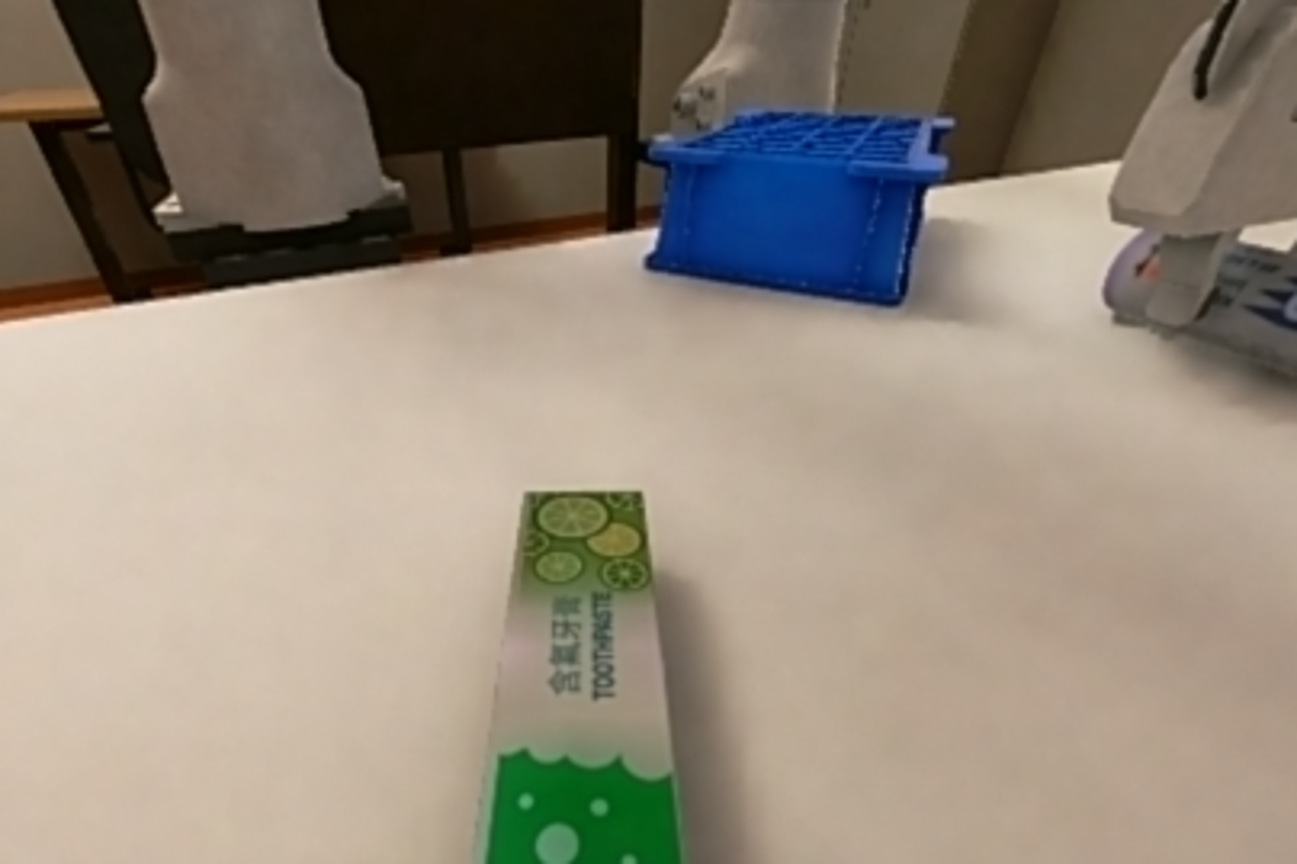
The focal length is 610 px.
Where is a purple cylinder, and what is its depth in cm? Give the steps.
Location: (1272, 316)
Edge pixels: (1262, 362), (1287, 250)
Size in pixels = √((1287 − 1262)² + (362 − 250)²) = 115 px
Actual size ≈ 5.0 cm
Depth = focal length × actual size ÷ size in pixels = 610 × 5.0 ÷ 115 = 26.5 cm
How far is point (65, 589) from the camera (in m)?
0.18
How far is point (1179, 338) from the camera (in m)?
0.32
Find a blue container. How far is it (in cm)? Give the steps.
Location: (845, 223)
Edge pixels: (665, 195), (923, 214)
Size in pixels = √((923 − 665)² + (214 − 195)²) = 259 px
Actual size ≈ 15.0 cm
Depth = focal length × actual size ÷ size in pixels = 610 × 15.0 ÷ 259 = 35.3 cm
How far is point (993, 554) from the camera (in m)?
0.19
